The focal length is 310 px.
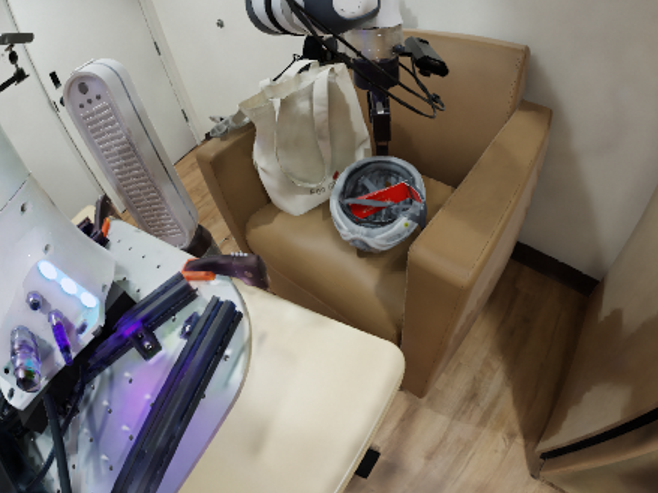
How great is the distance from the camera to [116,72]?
620mm

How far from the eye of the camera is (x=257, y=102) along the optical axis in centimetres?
73.3

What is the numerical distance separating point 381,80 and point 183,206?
0.811 metres

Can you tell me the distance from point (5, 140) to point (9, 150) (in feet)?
0.038

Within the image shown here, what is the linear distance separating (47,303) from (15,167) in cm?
12.8

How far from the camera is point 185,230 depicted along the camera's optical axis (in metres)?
0.999

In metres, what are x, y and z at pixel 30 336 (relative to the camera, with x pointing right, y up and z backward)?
(-0.269, -0.084, -0.184)

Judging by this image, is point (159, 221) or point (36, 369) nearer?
point (36, 369)

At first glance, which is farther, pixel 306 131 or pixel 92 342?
pixel 306 131

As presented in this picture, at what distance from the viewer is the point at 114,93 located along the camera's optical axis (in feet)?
2.037

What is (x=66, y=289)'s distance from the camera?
0.213 m

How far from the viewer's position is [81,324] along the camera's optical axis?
0.233m

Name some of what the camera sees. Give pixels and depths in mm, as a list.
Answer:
- cream canvas tote bag (294, 117): 709 mm
- red box (397, 191): 660 mm
- white elongated appliance (96, 108): 647 mm

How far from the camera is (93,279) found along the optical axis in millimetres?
250

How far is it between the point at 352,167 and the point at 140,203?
72.3 centimetres

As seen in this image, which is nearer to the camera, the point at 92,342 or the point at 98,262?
the point at 92,342

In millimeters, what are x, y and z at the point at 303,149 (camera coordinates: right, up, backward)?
(-61, 239, -741)

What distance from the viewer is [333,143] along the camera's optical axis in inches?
29.38
